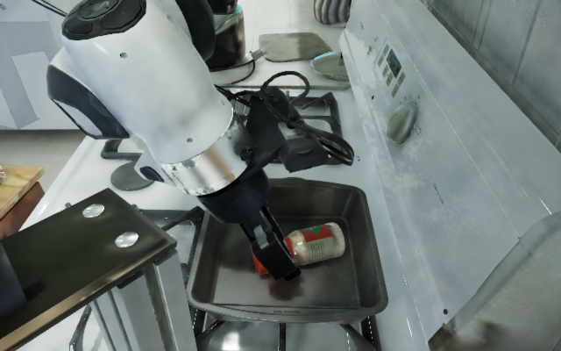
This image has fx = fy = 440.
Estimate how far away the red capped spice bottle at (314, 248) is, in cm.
54.1
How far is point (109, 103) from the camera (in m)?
0.349
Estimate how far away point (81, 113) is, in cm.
38.3
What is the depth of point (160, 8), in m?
0.331
